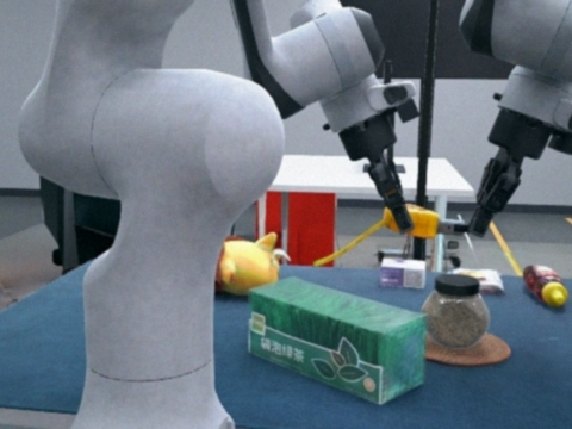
- Point <218, 101> to the jar near <465, 321>, how far in inches? Reply in plain English.
- approx 24.8 inches
- Distance of the green tea bag box near <343, 359> from the lens in inches? Reply in plain English.
- About 33.4 inches.
- Pick the farther one: the yellow tape measure near <426, 228> or point <141, 422>. Reply in plain English.
- I'd go with the yellow tape measure near <426, 228>.
- Depth to the jar near <465, 321>, please. Answer in inches. Reply in plain English.
- It's about 37.9 inches away.
- What's the camera's distance to point <224, 356> in inches? Reply in plain English.
- That's 37.8 inches.
